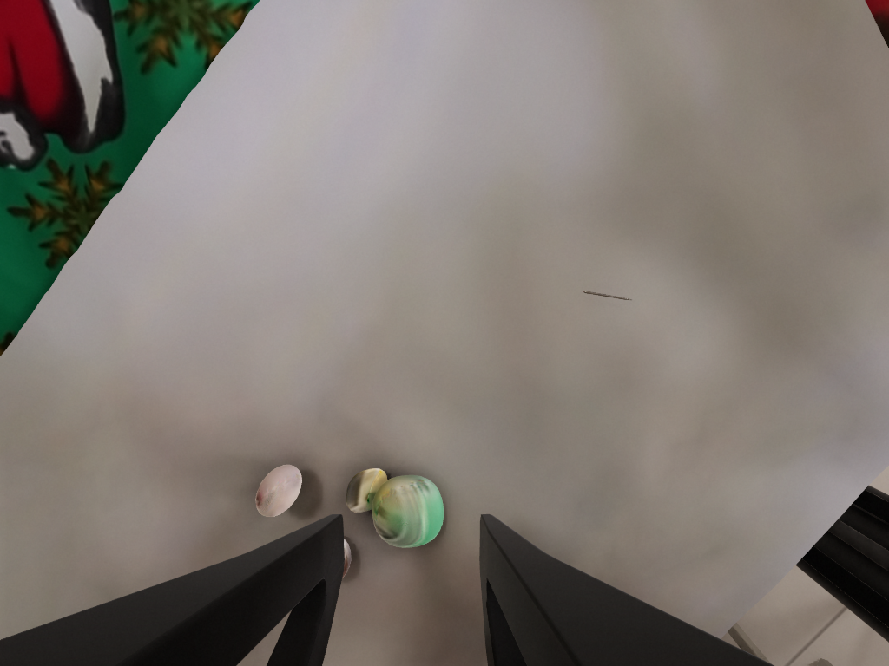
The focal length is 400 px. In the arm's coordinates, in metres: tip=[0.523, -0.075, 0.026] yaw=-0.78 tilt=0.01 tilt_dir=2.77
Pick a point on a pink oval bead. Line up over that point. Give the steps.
Pink oval bead: at (281, 489)
Going straight down, the gripper lands at: (423, 455)
Offset right in the picture ≈ -0.046 m
Offset up in the picture ≈ -0.006 m
Picture right, in the arm's axes = (cos(yaw), sin(yaw)) = (cos(-0.78), sin(-0.78)) = (0.711, -0.703)
Picture up, in the arm's axes = (-sin(yaw), cos(yaw)) = (0.703, 0.711)
Move = offset right × picture right + offset up × picture up = -0.046 × (0.711, -0.703) + (-0.006) × (0.703, 0.711) = (-0.037, 0.028) m
Target = tip + move = (0.523, -0.075) + (-0.037, 0.028) = (0.486, -0.047) m
Distance to move = √((-0.037)² + 0.028²) = 0.046 m
Lined up before moving (within 0.02 m)? 0.046 ≥ 0.02, so no
